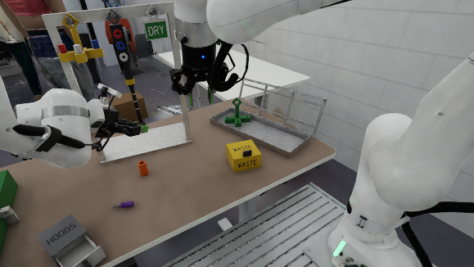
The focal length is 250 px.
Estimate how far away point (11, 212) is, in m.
0.67
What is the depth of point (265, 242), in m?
0.77
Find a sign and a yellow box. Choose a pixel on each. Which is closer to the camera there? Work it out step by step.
Sign: pixel (151, 28), depth ≈ 69.5 cm
Yellow box: pixel (246, 155), depth ≈ 78.1 cm
Depths: 69.5 < 78.1
Closer to the camera: sign
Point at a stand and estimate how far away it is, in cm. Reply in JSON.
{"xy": [113, 152], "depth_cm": 93.4}
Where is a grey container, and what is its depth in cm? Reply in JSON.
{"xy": [288, 141], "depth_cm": 92.5}
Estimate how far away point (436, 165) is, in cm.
40.9
